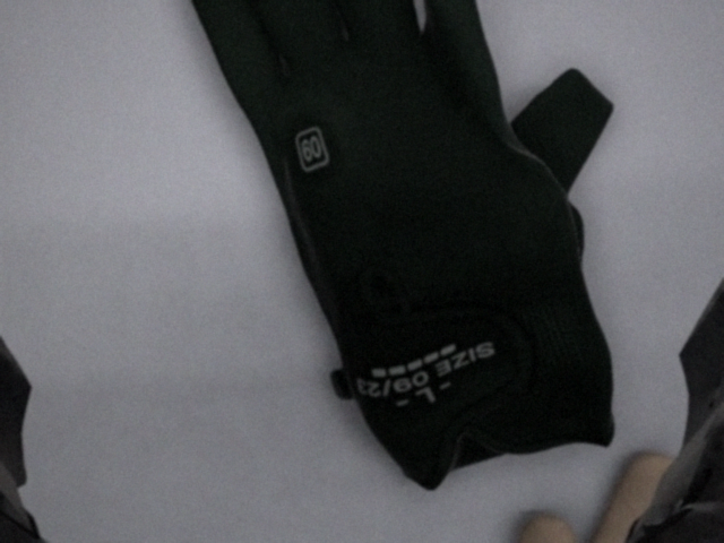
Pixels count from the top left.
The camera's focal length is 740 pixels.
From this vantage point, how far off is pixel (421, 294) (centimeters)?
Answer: 23 centimeters
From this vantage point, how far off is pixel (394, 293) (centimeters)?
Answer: 23 centimeters
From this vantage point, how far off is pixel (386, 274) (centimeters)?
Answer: 23 centimeters
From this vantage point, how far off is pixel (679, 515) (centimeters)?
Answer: 7 centimeters
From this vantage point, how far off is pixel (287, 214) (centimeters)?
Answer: 24 centimeters
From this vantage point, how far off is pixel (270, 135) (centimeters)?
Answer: 23 centimeters
